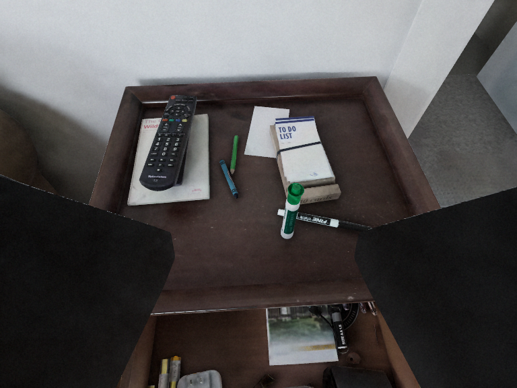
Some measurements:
is the gripper right of the notepad at (301, 135)
Reply YES or NO.

NO.

is the black battery at (342, 341) on the gripper's right side
Reply YES or NO.

YES.

how far ahead of the gripper tips is the marker at (319, 219) along its axis
In cm, please. Tell me briefly.

About 26.0 centimetres.

How should the TCP move vertically in its camera image, up or down, to point straight at the black battery at (342, 341)? Tell me briefly.

Direction: down.

Give me the fingertip distance to the green dry erase marker at (285, 234). In cm, please. Tell me briefly.

It measures 29.4 centimetres.

How far forward until the jaws are level with the black battery at (342, 341) in cm? Tell me briefly.

Close to 18.3 centimetres.

In gripper-forward terms, how far away is the black remote control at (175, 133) from the tips in cm? Tell me briefly.

Something like 35.8 centimetres.

